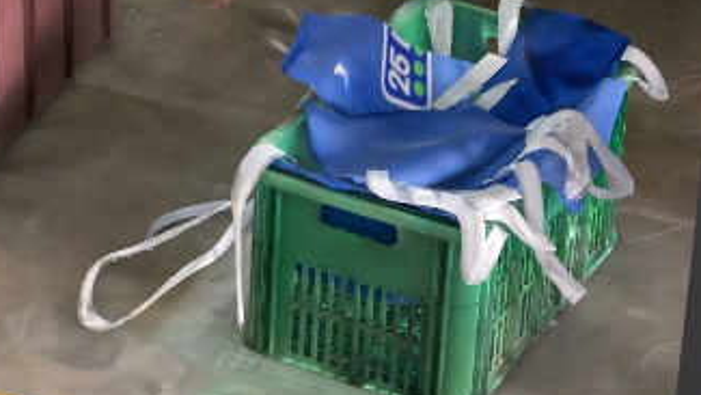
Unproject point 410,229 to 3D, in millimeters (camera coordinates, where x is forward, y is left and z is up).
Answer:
(4068, -72, -39)

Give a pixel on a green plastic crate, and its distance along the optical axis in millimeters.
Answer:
(421, 240), 4087 millimeters

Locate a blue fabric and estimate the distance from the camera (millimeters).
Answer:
[607, 100], 4306 millimeters

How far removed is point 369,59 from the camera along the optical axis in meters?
4.360

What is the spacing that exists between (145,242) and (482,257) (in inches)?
23.47

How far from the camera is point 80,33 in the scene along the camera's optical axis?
15.816 feet

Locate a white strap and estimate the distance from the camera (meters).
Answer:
(85,318), 4.300 meters

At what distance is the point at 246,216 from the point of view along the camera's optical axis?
169.97 inches

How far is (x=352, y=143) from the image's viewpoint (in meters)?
4.249

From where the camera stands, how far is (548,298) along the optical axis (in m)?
4.374

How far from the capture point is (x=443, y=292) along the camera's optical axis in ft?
13.480

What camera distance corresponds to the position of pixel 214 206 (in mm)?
4538

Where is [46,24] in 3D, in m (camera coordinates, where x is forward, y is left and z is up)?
(4.696, 0.423, 0.240)

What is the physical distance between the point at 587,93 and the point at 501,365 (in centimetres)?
38.2

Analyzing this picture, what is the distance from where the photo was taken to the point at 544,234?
410.5 cm
